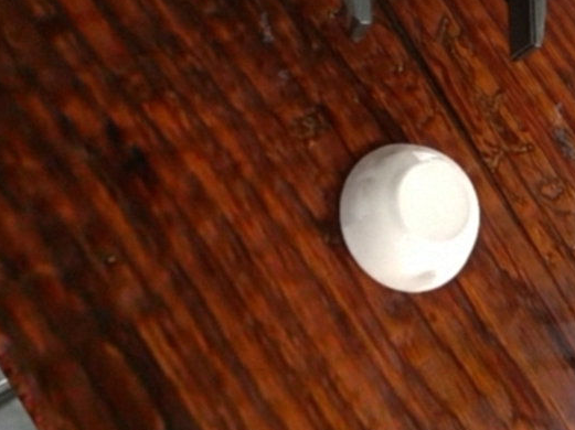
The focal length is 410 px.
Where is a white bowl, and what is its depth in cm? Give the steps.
Pixel: (424, 243)
Edges: (409, 144), (409, 291)
Span in the image = 291 - 144 = 147 px
Actual span ~ 9.2 cm
Depth = focal length * actual span / span in the image = 410 * 9.2 / 147 = 25.7 cm
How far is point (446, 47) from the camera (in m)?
0.331
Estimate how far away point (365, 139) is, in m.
0.285
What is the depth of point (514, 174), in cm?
31.5
